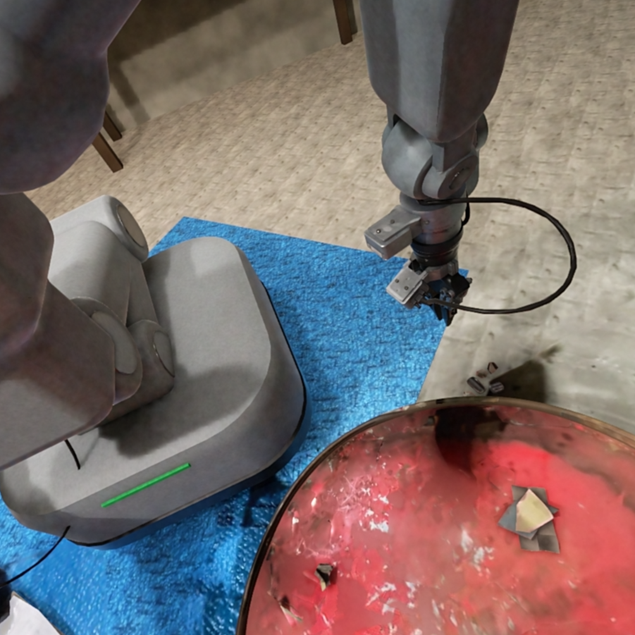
1. Distance from the pale yellow-green scrap at pixel 531,516 to pixel 442,277? Roughly is fine.
approx. 30 cm
2. What is the distance between the camera and pixel 179,408? Roughly is fine.
approx. 64 cm
3. What is the depth value of the pale yellow-green scrap at pixel 531,516? Roughly is fine.
approx. 43 cm
4. Report the depth value at pixel 26,266. Roughly is fine.
approx. 34 cm
5. Find the depth of pixel 442,277. Roughly is fine.
approx. 53 cm
6. What's the distance between pixel 26,266 and pixel 179,408? Roughly is fine.
approx. 36 cm
